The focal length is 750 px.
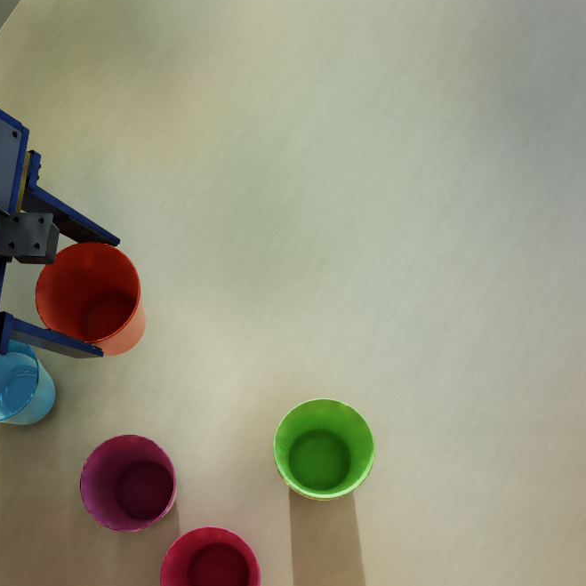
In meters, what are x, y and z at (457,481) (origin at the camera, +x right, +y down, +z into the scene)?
(0.143, 0.166, 0.660)

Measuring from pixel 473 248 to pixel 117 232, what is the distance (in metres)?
0.339

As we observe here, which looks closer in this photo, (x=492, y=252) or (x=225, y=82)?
(x=492, y=252)

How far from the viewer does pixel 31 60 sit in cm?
79.8

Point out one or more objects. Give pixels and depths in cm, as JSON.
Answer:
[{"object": "green plastic cup", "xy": [317, 432], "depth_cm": 65.0}, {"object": "pink plastic cup", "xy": [192, 585], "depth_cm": 62.0}, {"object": "purple plastic cup", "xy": [116, 499], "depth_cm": 63.9}]

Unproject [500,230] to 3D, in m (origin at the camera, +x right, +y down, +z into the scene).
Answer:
(0.191, -0.055, 0.738)

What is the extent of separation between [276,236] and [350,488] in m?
0.273

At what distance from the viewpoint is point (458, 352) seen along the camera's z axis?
0.699 meters

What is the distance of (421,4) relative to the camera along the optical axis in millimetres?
819

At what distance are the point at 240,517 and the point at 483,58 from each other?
507mm

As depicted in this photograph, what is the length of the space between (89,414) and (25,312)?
0.121m

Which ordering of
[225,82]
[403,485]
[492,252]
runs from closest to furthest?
[403,485] < [492,252] < [225,82]

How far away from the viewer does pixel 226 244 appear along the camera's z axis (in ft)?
2.401

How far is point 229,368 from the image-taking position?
0.691 m

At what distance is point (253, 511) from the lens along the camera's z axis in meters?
0.648

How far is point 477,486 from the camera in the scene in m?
0.659

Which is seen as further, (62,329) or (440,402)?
(440,402)

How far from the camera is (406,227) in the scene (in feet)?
2.424
